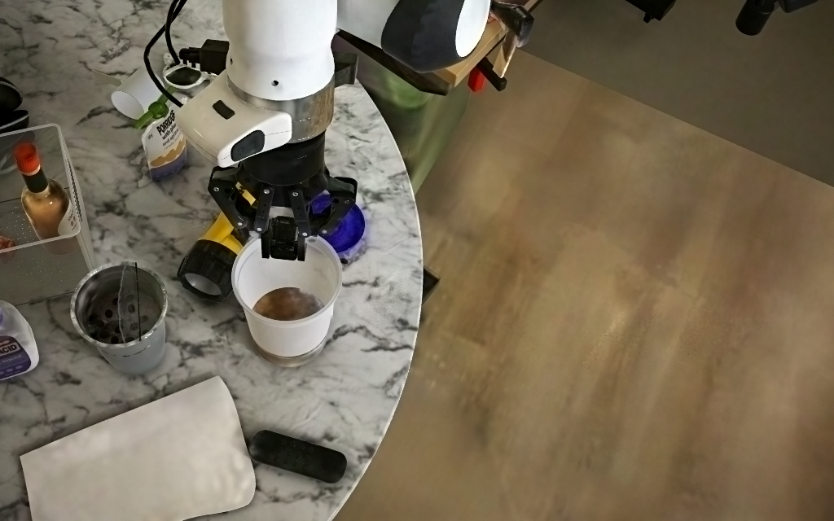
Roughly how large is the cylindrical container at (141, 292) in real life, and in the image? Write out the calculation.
Real span ≈ 11.8 cm
Edge pixels: (87, 274), (163, 348)
Span in pixels = √((163 - 87)² + (348 - 274)²) = 106 px
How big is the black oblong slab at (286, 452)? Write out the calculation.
Real span ≈ 10.9 cm
Edge pixels: (250, 442), (346, 471)
Span in pixels = √((346 - 250)² + (471 - 442)²) = 100 px
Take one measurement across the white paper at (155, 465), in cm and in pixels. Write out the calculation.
Real span ≈ 22.7 cm
Edge pixels: (30, 507), (243, 436)
Span in pixels = √((243 - 30)² + (507 - 436)²) = 225 px
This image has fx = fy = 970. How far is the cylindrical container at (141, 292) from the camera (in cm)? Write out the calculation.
Distance from the camera = focal length × real span / span in pixels = 970 × 11.8 / 106 = 108.0 cm
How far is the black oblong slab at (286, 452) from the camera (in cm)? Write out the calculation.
Distance from the camera = focal length × real span / span in pixels = 970 × 10.9 / 100 = 105.7 cm
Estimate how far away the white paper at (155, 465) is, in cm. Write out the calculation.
Distance from the camera = focal length × real span / span in pixels = 970 × 22.7 / 225 = 97.9 cm
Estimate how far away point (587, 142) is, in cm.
221.9
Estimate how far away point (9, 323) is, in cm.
98.6
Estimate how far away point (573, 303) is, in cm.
201.4
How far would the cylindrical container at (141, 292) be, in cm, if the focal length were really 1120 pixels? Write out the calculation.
Distance from the camera = focal length × real span / span in pixels = 1120 × 11.8 / 106 = 124.7 cm
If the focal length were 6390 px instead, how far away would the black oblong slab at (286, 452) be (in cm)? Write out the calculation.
Distance from the camera = focal length × real span / span in pixels = 6390 × 10.9 / 100 = 696.5 cm
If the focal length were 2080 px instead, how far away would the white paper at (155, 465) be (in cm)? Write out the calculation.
Distance from the camera = focal length × real span / span in pixels = 2080 × 22.7 / 225 = 209.8 cm
